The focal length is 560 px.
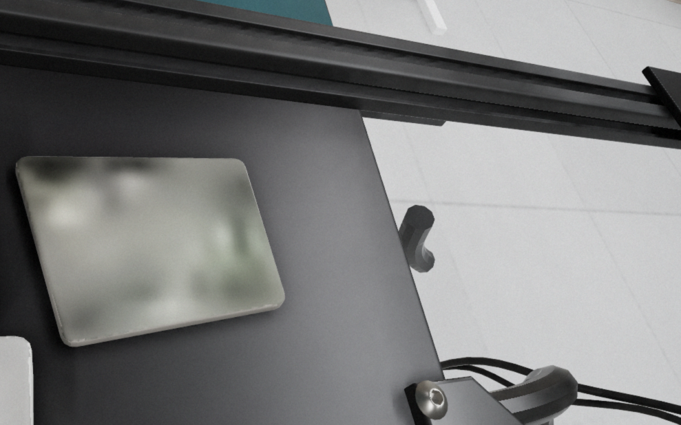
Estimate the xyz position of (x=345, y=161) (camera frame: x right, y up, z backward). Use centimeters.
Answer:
(0.1, 1.7, -18.4)

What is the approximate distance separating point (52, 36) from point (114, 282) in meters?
0.071

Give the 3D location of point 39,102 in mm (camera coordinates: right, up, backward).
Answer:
(-82, 30, -147)

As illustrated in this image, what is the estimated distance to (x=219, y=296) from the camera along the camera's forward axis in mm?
135

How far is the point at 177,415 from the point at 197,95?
96 mm

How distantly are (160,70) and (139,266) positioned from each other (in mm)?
65

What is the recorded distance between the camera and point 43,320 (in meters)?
0.119

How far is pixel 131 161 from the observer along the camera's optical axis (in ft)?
0.473

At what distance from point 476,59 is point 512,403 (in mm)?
125

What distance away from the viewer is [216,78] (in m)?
0.172

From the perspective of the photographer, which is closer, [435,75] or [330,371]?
[330,371]

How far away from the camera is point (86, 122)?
150 millimetres

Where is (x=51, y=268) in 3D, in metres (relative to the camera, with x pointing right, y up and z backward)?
(-0.064, -0.013, -0.121)

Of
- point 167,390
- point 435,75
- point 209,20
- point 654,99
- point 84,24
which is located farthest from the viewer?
point 654,99

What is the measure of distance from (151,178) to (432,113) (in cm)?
11.2

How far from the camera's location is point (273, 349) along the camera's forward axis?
0.138m

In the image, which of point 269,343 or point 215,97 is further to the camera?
point 215,97

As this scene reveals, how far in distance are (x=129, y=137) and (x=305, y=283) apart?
64 mm

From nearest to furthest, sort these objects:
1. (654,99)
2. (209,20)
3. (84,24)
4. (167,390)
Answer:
1. (167,390)
2. (84,24)
3. (209,20)
4. (654,99)

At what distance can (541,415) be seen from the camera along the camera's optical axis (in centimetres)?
15.9

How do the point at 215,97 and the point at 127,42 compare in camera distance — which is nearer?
the point at 127,42

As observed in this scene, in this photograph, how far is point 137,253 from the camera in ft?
0.431

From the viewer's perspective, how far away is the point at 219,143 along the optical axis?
16.6cm
